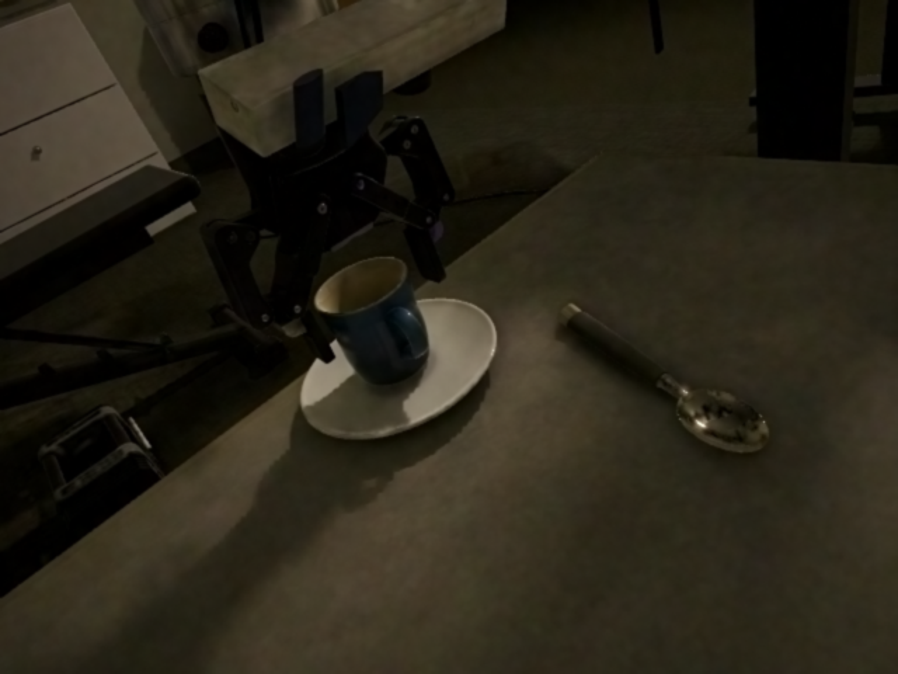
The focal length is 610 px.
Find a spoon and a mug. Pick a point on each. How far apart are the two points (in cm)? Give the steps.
Spoon: pixel (700, 413), depth ~ 31.1 cm
Mug: pixel (368, 334), depth ~ 37.2 cm
Difference across the image ~ 18.3 cm
Depth difference = 37.2 - 31.1 = 6.1 cm
Straight-line distance = sqrt(difference across the image**2 + depth difference**2) = sqrt(18.3**2 + 6.1**2) = 19.3 cm
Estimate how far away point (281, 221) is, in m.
0.315
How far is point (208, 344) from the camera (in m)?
1.421
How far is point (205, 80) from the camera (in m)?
0.223
